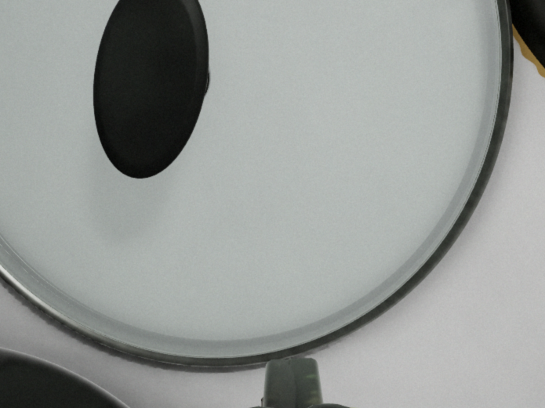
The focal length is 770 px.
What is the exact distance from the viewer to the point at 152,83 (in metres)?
0.239

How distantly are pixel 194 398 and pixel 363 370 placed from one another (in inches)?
2.90

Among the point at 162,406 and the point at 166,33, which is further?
the point at 162,406

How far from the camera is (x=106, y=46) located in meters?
0.238

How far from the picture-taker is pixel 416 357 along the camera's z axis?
30.7 centimetres

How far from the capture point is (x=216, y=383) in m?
0.325

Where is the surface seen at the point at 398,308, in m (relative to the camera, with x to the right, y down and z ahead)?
(0.050, 0.041, 0.304)

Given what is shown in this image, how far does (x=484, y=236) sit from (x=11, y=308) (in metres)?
0.200

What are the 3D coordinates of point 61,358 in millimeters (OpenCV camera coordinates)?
(-91, 67, 334)

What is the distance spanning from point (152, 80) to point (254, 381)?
0.468 feet

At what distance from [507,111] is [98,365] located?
0.197m

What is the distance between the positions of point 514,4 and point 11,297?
0.234 m

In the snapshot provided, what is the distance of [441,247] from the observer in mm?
284

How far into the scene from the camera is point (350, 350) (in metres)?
0.311

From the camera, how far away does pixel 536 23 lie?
0.888 ft

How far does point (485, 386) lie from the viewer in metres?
0.305

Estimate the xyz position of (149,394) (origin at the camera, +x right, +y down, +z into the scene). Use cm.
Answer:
(-5.3, 8.2, 33.1)

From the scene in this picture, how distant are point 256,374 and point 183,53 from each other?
0.146 metres

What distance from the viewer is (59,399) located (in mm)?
283
